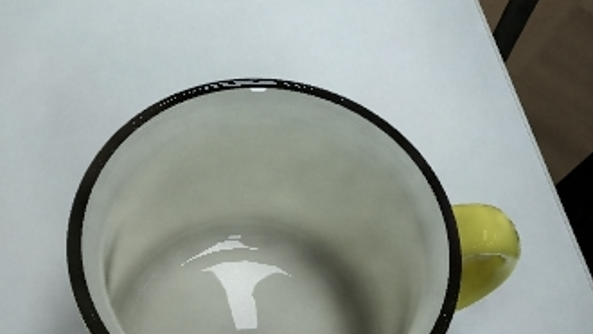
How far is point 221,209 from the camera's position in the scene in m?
0.31

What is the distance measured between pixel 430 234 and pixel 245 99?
6.2cm

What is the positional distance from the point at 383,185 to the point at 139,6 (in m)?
0.16

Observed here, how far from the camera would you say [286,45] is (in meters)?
0.38

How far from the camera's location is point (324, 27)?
1.274ft

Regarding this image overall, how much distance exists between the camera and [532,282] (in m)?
0.34

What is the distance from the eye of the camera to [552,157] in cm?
125.2

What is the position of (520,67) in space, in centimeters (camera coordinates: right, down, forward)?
(31.3, -13.9, 132.2)

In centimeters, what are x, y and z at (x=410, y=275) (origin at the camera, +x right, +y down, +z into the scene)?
(3.2, 3.0, 26.4)

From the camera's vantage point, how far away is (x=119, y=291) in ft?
0.98

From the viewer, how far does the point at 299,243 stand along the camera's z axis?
0.32m

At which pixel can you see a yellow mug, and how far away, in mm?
[309, 219], 312 mm

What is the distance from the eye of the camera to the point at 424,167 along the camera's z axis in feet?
0.84

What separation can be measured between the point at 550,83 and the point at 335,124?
1108 millimetres
